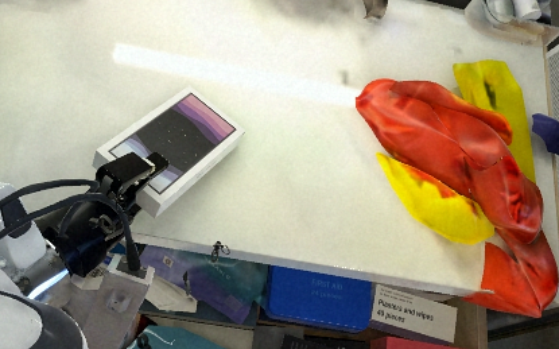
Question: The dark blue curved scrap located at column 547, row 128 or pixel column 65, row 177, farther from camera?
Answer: The more distant is the dark blue curved scrap located at column 547, row 128.

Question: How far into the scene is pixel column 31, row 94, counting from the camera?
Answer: Around 70.7 cm.

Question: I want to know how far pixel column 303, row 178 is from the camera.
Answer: 74.9 cm or so.

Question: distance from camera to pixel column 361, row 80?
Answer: It's about 83.3 cm away.

